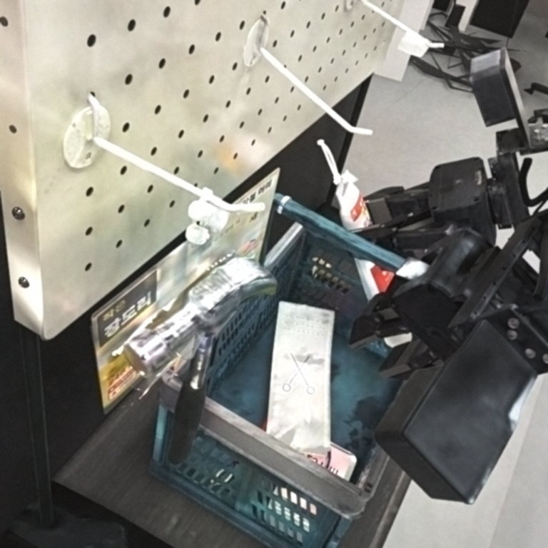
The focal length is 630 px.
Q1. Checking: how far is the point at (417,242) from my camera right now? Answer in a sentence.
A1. The point at (417,242) sits about 0.559 m away.

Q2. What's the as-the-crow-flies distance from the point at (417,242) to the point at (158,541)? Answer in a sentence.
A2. The distance is about 0.359 m.

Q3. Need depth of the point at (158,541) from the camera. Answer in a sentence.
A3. It's about 0.576 m away.

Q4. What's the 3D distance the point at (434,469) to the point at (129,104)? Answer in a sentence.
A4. That's roughly 0.241 m.

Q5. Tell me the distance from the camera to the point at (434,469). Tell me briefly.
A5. 0.275 m from the camera.

